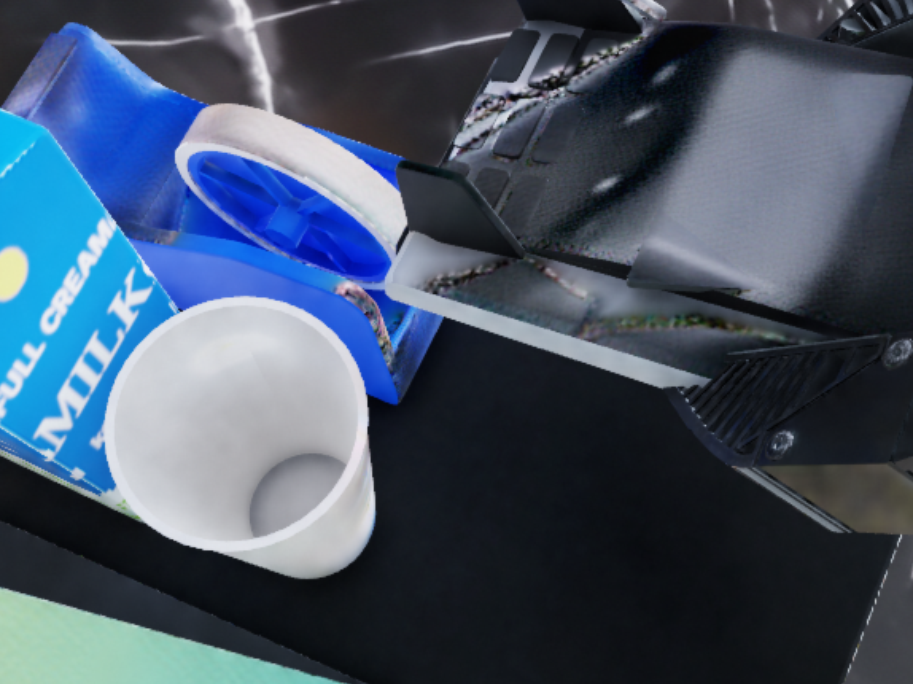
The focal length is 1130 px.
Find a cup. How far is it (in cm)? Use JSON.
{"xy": [239, 423], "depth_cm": 36.6}
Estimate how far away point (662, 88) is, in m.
0.246
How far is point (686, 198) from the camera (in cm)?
23.1
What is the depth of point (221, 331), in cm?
31.0
